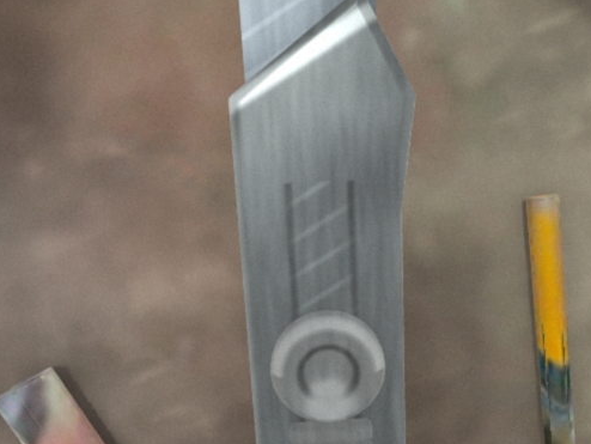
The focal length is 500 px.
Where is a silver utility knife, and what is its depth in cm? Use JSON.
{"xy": [329, 50], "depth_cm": 5.9}
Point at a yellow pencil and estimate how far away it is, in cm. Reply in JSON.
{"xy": [560, 442], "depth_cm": 13.2}
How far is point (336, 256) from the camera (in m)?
0.06
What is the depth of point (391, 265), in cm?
6.4
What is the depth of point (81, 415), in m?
0.13
